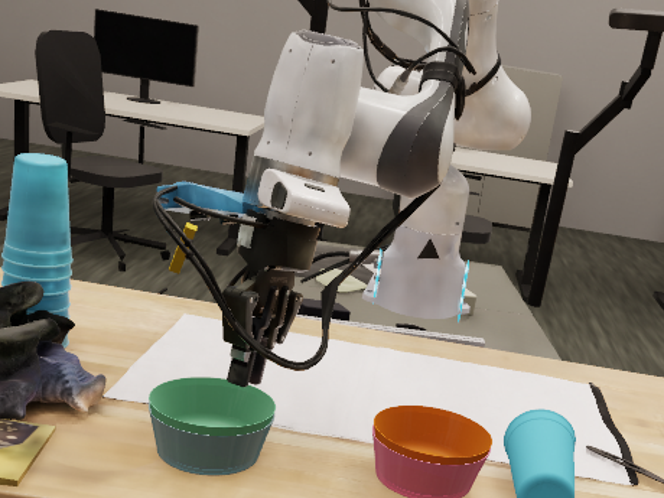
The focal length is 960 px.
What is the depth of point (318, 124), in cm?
91.2
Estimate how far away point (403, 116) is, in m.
0.975
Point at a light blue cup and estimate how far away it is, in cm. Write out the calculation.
Location: (26, 238)
Opposite edges: (36, 153), (36, 268)
Apparent size = 268 − 153 = 115 px
True size ≈ 12.7 cm
Depth = focal length × true size ÷ apparent size = 960 × 12.7 ÷ 115 = 106.0 cm
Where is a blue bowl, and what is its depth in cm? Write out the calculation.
Location: (241, 449)
Opposite edges: (154, 436), (262, 446)
Apparent size = √((262 − 154)² + (446 − 436)²) = 108 px
True size ≈ 10.1 cm
Depth = focal length × true size ÷ apparent size = 960 × 10.1 ÷ 108 = 89.8 cm
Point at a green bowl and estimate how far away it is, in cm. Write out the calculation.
Location: (205, 397)
Opposite edges: (150, 406), (275, 406)
Apparent size = 275 − 150 = 125 px
True size ≈ 12.2 cm
Depth = focal length × true size ÷ apparent size = 960 × 12.2 ÷ 125 = 93.7 cm
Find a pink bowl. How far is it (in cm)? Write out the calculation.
Location: (435, 477)
Opposite edges: (375, 458), (474, 479)
Apparent size = √((474 − 375)² + (479 − 458)²) = 101 px
True size ≈ 9.9 cm
Depth = focal length × true size ÷ apparent size = 960 × 9.9 ÷ 101 = 94.1 cm
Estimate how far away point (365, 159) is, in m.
0.991
